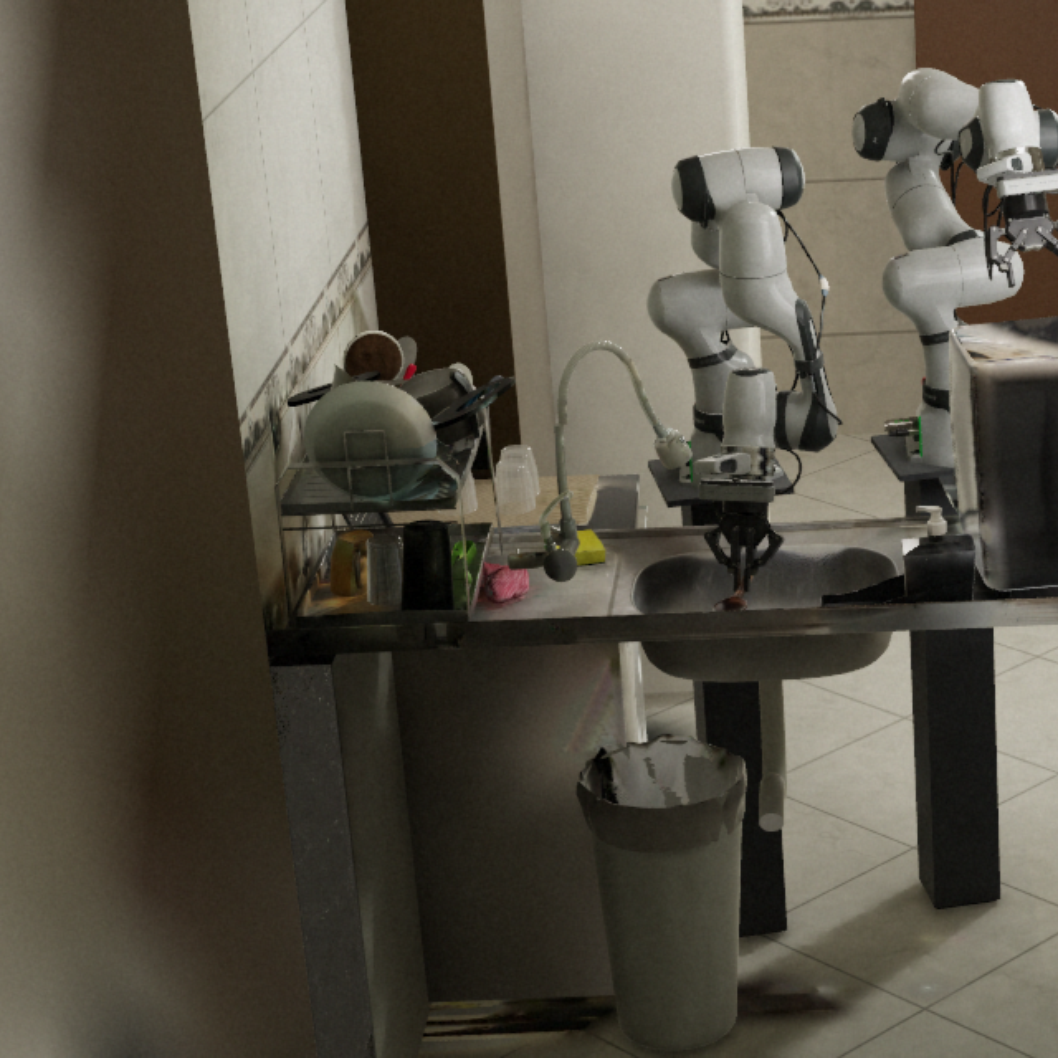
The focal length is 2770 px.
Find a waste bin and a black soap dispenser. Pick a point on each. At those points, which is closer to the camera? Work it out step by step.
Waste bin: at (680, 919), depth: about 473.4 cm
Black soap dispenser: at (931, 572), depth: about 421.2 cm
Comparison: 421.2 < 473.4
Closer: black soap dispenser
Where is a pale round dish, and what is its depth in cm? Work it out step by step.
Location: (349, 415)
Opposite edges: (306, 423), (431, 418)
Apparent size = sqrt((431 - 306)^2 + (423 - 418)^2) = 125 px
Physical size: about 18.8 cm
Distance = focal length * physical size / apparent size = 2770 * 18.8 / 125 = 416.6 cm
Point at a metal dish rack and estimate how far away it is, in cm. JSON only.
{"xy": [453, 470], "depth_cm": 436.4}
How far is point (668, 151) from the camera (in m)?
5.89
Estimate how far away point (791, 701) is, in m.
6.26
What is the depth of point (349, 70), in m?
5.14
